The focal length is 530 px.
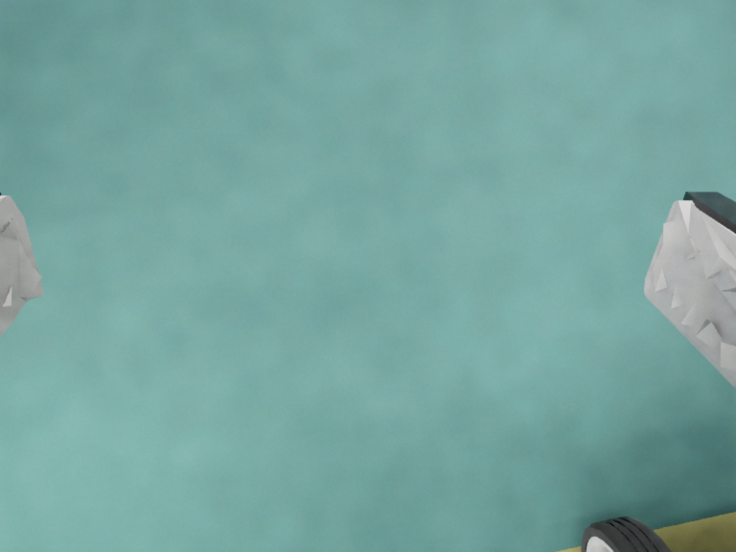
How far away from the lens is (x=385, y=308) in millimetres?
602

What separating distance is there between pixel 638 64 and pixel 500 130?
0.18 metres

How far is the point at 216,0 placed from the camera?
577 millimetres

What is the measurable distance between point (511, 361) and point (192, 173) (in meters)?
0.42

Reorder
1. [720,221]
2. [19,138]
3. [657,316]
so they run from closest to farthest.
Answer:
[720,221] → [19,138] → [657,316]

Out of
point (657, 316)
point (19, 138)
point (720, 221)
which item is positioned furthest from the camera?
point (657, 316)

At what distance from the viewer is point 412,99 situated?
1.951 feet

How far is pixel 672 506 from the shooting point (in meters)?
0.63

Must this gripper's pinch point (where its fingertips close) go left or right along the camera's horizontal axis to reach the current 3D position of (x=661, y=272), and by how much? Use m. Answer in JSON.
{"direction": "right", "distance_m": 0.043}

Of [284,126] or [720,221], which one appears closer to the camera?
[720,221]

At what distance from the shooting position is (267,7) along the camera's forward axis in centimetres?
58.1

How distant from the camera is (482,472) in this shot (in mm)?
616

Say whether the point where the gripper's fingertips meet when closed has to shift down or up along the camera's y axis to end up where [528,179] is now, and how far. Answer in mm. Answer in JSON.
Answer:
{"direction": "up", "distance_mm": 107}

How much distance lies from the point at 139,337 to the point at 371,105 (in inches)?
14.44

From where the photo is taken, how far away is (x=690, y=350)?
2.057 ft

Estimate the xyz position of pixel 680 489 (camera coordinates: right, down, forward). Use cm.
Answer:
(37.7, 25.7, 63.3)

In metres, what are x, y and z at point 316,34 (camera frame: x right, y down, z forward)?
(-0.057, -0.268, 0.585)

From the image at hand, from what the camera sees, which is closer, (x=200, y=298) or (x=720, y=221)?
(x=720, y=221)

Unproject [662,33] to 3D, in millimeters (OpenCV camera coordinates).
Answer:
(342, -282, 611)

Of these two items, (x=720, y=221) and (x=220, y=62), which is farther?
(x=220, y=62)

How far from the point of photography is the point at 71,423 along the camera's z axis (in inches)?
22.98

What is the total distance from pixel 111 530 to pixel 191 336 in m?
0.24

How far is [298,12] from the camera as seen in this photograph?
583 millimetres

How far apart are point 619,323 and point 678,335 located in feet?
0.24

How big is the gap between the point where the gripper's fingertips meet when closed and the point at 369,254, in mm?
527

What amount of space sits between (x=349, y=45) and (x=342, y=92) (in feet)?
0.17

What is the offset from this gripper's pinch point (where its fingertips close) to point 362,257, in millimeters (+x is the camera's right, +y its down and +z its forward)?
(-4, -17, 526)
